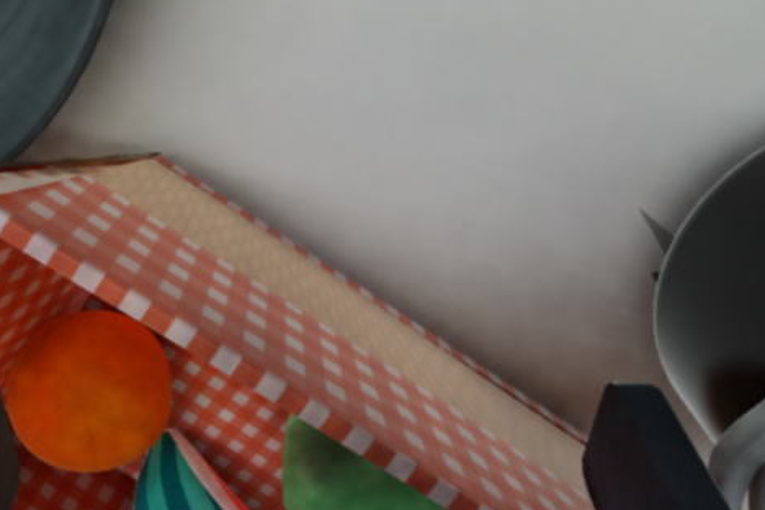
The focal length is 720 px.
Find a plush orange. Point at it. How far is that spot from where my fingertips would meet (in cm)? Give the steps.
Where the fingertips would meet: at (300, 365), depth: about 11.8 cm
Plush orange: at (77, 362), depth: about 23.0 cm
Ahead = object depth - fingertip depth = 23.0 - 11.8 = 11.2 cm
Right of the fingertips: about -6.8 cm
Down from the fingertips: about 2.8 cm
Straight-line distance = sqrt(ahead^2 + right^2 + down^2) = sqrt(11.2^2 + (-6.8)^2 + 2.8^2) = 13.4 cm
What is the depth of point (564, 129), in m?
0.21
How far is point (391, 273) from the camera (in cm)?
24.4
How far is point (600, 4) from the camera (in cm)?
19.8
